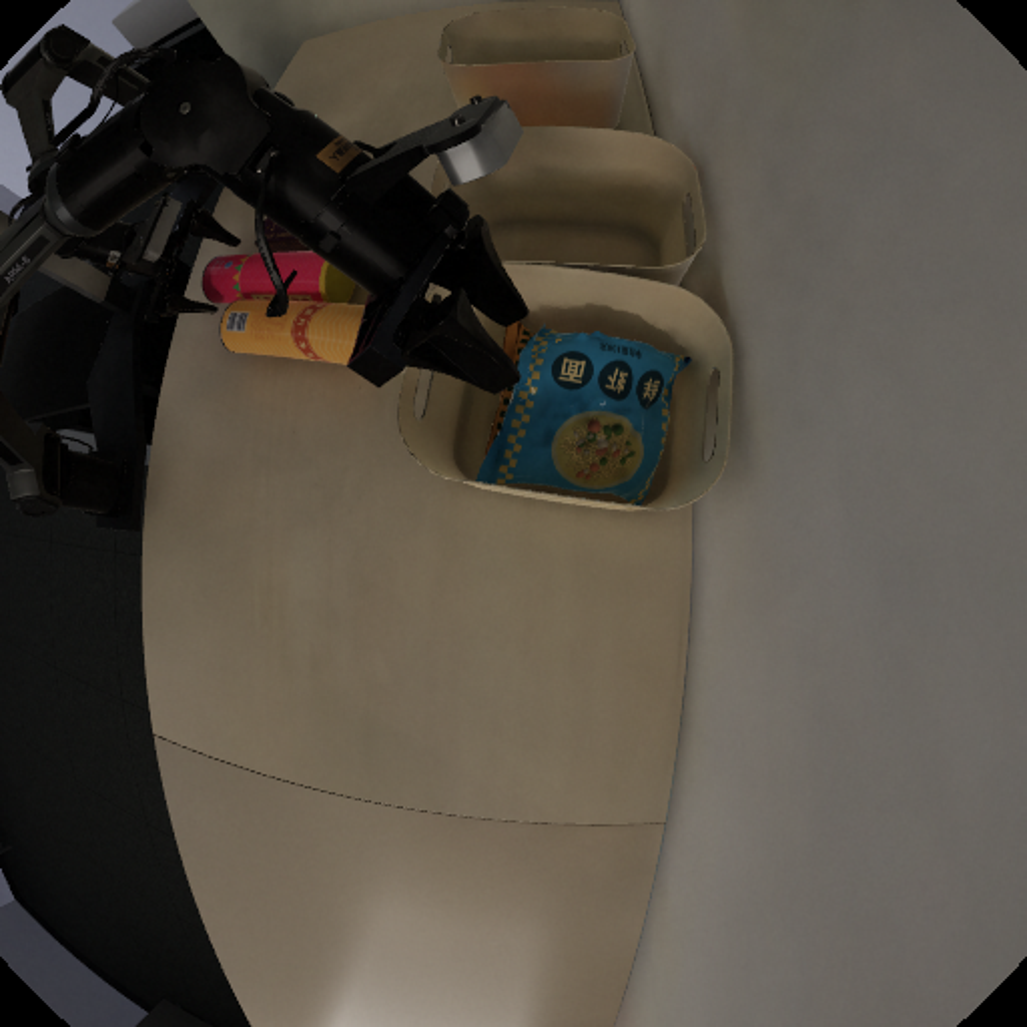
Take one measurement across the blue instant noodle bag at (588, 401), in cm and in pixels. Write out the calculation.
Actual size ≈ 12.9 cm
Edges: (562, 489), (609, 337)
Size in the image = √((609 − 562)² + (489 − 337)²) = 159 px
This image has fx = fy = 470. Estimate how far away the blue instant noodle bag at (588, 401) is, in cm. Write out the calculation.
Depth = focal length × actual size ÷ size in the image = 470 × 12.9 ÷ 159 = 38.1 cm
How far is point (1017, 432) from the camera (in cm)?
7.7
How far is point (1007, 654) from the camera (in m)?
0.077
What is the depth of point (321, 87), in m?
0.556
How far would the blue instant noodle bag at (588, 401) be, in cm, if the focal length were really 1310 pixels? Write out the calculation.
Depth = focal length × actual size ÷ size in the image = 1310 × 12.9 ÷ 159 = 106.3 cm
